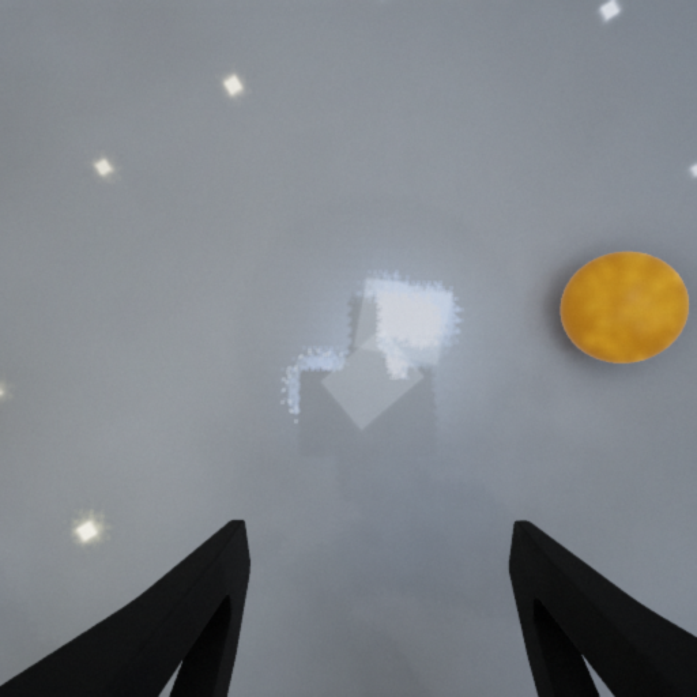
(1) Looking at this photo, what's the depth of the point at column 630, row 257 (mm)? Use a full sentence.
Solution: The camera is separated from the point at column 630, row 257 by 161 mm.
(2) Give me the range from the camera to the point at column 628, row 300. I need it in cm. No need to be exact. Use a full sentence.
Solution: The point at column 628, row 300 is at a depth of 15 cm.
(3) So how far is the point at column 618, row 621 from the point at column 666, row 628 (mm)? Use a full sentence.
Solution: The real-world distance between the point at column 618, row 621 and the point at column 666, row 628 is approximately 6 mm.
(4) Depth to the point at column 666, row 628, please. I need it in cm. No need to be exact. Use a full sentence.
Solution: The point at column 666, row 628 sits 6 cm from the camera.
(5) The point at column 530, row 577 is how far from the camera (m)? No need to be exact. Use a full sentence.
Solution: From where the picture was taken, the point at column 530, row 577 is about 0.09 m away.
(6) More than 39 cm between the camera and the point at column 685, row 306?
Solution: nope
